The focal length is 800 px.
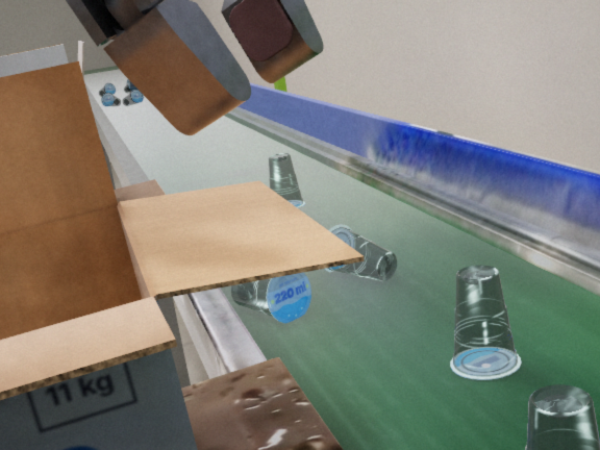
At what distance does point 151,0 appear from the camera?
0.314m

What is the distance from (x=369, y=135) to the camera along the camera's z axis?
1.461 meters

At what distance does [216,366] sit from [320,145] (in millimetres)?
997

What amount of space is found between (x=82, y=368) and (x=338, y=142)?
141.3 cm

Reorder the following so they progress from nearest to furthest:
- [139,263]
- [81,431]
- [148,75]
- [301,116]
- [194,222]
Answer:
[148,75] < [81,431] < [139,263] < [194,222] < [301,116]

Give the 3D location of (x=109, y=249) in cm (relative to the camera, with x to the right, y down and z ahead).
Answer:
(-13.4, 1.7, 56.7)

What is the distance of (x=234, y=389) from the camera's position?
0.639 meters

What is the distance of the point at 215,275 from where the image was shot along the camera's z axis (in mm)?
383

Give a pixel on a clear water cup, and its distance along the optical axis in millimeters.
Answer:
(500, 359), 687 millimeters

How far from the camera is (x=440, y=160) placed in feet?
3.915

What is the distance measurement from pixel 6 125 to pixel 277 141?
1489 mm

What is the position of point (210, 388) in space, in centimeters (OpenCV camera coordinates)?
(-7.2, 13.2, 64.9)

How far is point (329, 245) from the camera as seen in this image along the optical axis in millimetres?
414

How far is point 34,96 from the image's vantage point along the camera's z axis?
534mm

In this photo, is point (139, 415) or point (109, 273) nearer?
point (139, 415)

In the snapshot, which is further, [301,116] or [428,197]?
[301,116]

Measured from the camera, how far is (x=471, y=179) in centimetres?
110.9

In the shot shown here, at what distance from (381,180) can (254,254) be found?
38.59 inches
